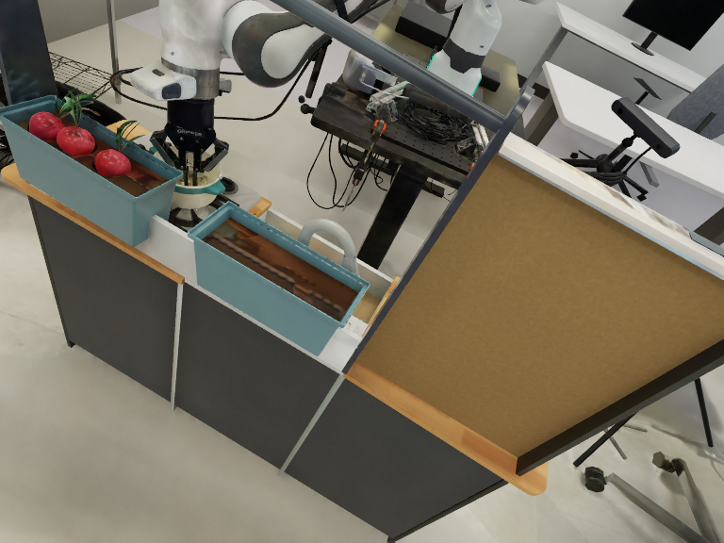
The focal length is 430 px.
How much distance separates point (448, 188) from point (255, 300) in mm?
1953

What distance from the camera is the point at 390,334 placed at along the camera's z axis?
681 mm

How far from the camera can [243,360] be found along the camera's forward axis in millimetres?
849

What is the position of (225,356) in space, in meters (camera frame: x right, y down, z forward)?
(-0.277, 0.173, 0.868)

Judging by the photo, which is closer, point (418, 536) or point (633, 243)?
point (633, 243)

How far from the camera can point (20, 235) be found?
133.4 cm

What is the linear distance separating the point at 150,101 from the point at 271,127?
0.56 m

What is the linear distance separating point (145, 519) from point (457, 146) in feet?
3.86

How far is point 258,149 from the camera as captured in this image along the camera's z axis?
6.710ft

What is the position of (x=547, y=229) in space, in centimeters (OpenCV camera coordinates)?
(20.8, -4.7, 47.9)

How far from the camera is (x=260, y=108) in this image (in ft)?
7.50

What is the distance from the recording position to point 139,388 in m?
1.16

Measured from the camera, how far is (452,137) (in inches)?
43.44

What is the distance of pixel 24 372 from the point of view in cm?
109.1

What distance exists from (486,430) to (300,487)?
24.79 inches

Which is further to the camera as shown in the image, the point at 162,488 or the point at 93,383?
the point at 93,383

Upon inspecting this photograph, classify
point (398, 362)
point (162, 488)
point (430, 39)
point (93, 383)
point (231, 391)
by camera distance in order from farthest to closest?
point (430, 39) > point (93, 383) > point (162, 488) > point (231, 391) > point (398, 362)
